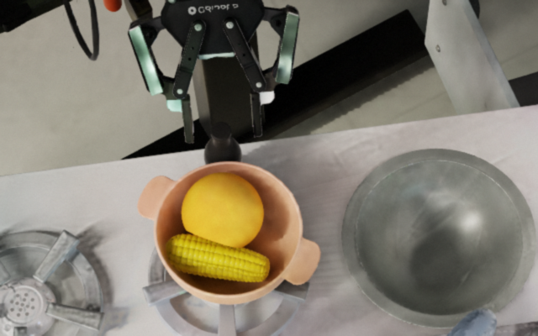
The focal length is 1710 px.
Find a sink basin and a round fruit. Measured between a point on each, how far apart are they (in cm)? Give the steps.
Sink basin: pixel (419, 267), depth ≈ 150.5 cm
Round fruit: pixel (214, 212), depth ≈ 136.7 cm
Offset in the image plane ≈ 18.3 cm
Depth offset = 150.5 − 136.7 = 13.8 cm
Total distance = √(offset in the image plane² + depth offset²) = √(18.3² + 13.8²) = 22.9 cm
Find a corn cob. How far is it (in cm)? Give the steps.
Location: (222, 262)
Opposite edges: (165, 247), (268, 274)
Apparent span = √((268 − 165)² + (274 − 247)²) = 106 px
True span ≈ 8.6 cm
Depth = focal length × true span ÷ apparent span = 1710 × 8.6 ÷ 106 = 138.7 cm
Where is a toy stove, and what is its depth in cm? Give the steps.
Location: (23, 300)
Opposite edges: (52, 236), (52, 324)
Apparent span = 324 − 236 = 88 px
True span ≈ 7.6 cm
Depth = focal length × true span ÷ apparent span = 1710 × 7.6 ÷ 88 = 147.7 cm
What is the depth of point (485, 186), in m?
1.49
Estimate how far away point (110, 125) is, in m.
2.50
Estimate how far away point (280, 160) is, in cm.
149.0
